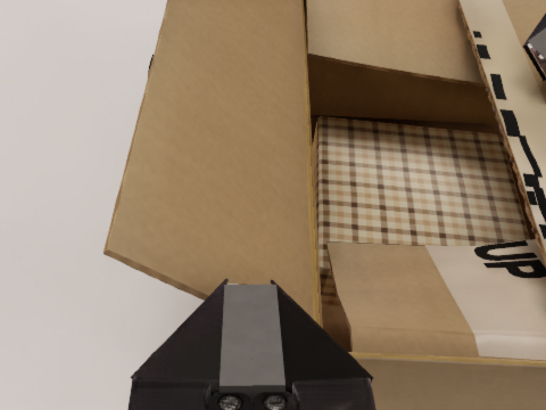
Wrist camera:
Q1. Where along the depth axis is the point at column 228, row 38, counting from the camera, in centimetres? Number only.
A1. 23.6

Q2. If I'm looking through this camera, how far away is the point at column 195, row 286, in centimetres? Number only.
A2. 16.7

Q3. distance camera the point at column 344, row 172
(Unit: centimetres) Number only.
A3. 33.3

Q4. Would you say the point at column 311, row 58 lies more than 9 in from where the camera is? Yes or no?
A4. Yes.

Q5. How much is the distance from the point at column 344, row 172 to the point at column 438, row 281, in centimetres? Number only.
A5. 11.2

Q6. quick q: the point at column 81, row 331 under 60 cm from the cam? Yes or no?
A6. Yes.

